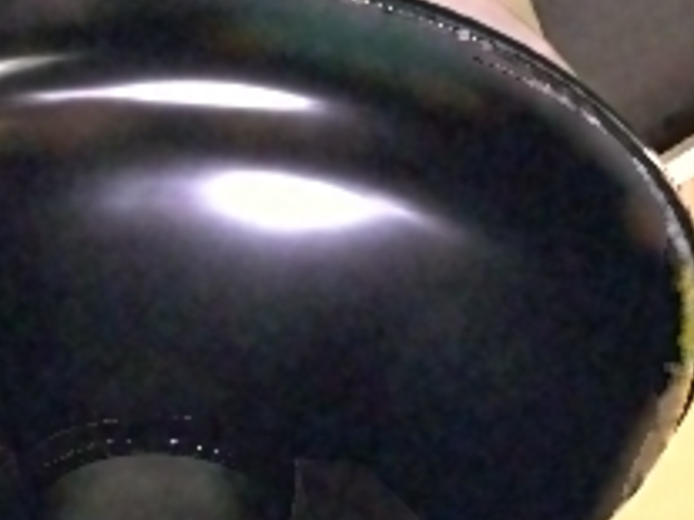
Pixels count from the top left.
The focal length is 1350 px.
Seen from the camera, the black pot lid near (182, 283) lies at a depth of 120 millimetres.
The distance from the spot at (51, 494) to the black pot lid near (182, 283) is 31 millimetres.
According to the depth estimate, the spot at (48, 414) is 131 millimetres from the camera.
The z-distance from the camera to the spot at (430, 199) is 118 millimetres.
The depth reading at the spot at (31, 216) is 114 millimetres.
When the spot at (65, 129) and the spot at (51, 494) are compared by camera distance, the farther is the spot at (51, 494).
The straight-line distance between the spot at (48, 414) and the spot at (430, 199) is 44 millimetres.
